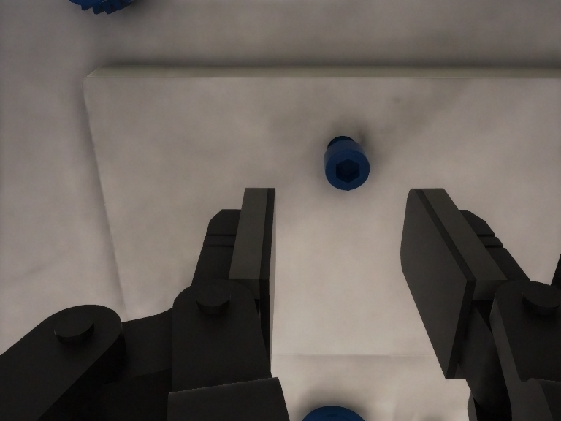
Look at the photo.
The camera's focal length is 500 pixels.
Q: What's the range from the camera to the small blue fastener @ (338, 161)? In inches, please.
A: about 5.4 in
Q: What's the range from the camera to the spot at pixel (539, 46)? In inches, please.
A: about 5.8 in
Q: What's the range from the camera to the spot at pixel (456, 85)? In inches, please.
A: about 5.5 in
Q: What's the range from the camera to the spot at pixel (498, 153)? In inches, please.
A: about 5.9 in
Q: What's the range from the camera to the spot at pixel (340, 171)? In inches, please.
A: about 5.6 in
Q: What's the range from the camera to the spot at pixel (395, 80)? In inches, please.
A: about 5.5 in
